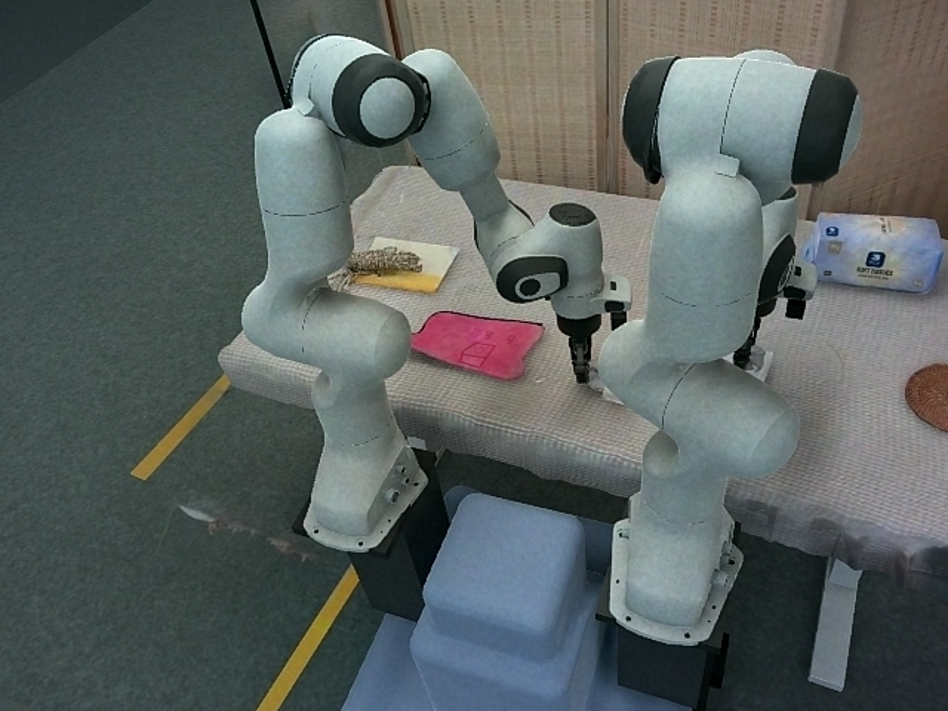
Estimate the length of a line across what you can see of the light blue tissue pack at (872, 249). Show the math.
True span ≈ 13.5 cm
Endpoints: (870, 287), (875, 214)
Apparent span = √((875 − 870)² + (287 − 214)²) = 73 px
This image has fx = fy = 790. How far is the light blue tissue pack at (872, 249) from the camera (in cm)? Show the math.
Distance = focal length × true span / apparent span = 790 × 13.5 / 73 = 146.1 cm
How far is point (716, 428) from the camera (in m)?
0.861
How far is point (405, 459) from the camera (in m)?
1.272
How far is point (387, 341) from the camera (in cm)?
102.8
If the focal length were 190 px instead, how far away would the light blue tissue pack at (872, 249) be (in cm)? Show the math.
Distance = focal length × true span / apparent span = 190 × 13.5 / 73 = 35.1 cm
